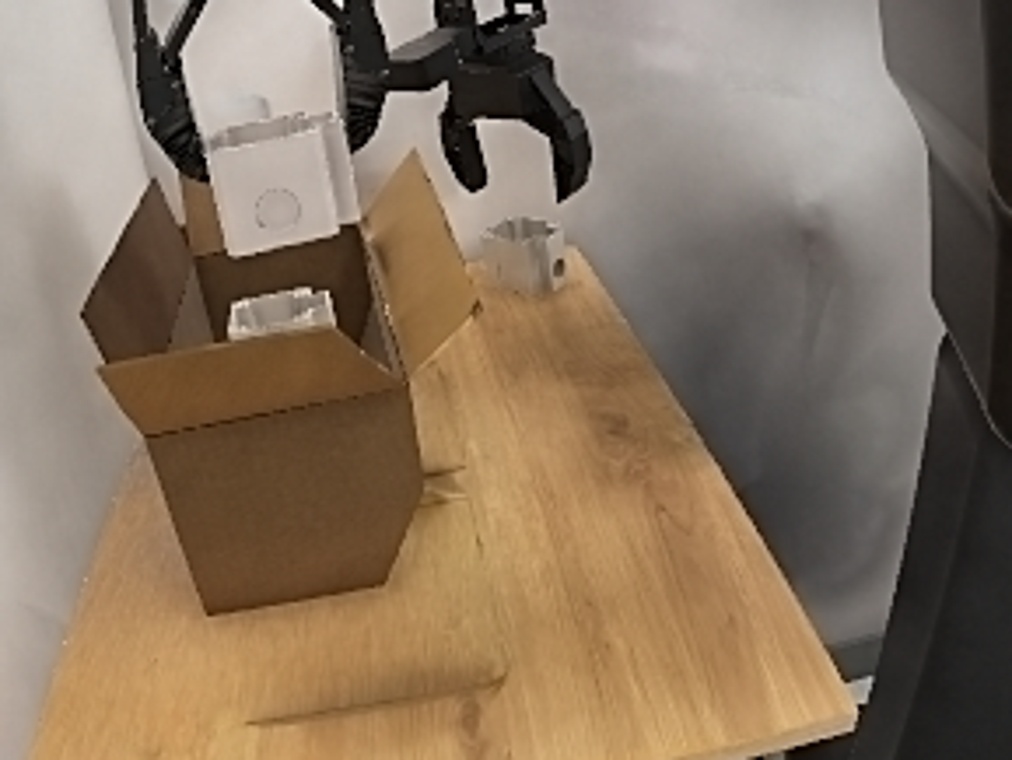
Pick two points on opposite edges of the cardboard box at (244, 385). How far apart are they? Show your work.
Actual span ≈ 16.1 cm
Edge pixels: (119, 407), (440, 353)
Apparent span = √((440 − 119)² + (407 − 353)²) = 326 px
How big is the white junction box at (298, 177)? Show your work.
Actual span ≈ 6.9 cm
Edge pixels: (213, 196), (349, 166)
Apparent span = √((349 − 213)² + (196 − 166)²) = 139 px
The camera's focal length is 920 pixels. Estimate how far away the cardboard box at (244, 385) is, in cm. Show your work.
Distance from the camera = focal length × actual span ÷ apparent span = 920 × 16.1 ÷ 326 = 45.4 cm
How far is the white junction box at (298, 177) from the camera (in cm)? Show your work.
Distance from the camera = focal length × actual span ÷ apparent span = 920 × 6.9 ÷ 139 = 45.7 cm
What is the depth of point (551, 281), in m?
0.832
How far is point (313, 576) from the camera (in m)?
0.511
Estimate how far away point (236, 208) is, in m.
0.430
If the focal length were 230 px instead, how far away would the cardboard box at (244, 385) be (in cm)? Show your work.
Distance from the camera = focal length × actual span ÷ apparent span = 230 × 16.1 ÷ 326 = 11.4 cm
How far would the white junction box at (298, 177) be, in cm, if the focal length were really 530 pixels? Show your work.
Distance from the camera = focal length × actual span ÷ apparent span = 530 × 6.9 ÷ 139 = 26.3 cm
